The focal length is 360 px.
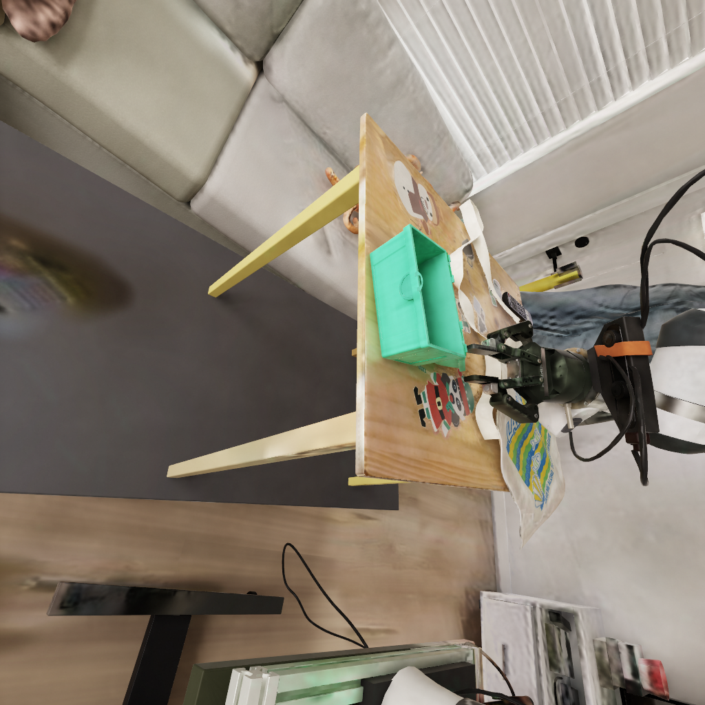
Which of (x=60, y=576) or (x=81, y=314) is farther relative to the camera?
(x=60, y=576)

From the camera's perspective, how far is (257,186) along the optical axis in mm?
1057

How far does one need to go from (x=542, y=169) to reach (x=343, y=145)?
919mm

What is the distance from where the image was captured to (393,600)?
162.8 centimetres

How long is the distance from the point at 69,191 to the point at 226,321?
0.376 meters

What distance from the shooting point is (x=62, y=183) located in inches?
26.78

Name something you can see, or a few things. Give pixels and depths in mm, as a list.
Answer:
- green box [415, 279]: 366 mm

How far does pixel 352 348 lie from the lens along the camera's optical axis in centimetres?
119.7

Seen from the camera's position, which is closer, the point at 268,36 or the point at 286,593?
the point at 268,36

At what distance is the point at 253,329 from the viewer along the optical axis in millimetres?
917

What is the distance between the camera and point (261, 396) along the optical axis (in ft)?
2.902

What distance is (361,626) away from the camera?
1.458 m

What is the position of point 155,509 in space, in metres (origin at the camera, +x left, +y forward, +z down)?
(0.562, 1.029, 0.449)

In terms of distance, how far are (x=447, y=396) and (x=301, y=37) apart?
1.238m

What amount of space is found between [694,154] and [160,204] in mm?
2044

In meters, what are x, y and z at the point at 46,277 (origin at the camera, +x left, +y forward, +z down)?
(0.528, 0.623, -0.129)

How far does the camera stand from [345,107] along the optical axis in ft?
4.134
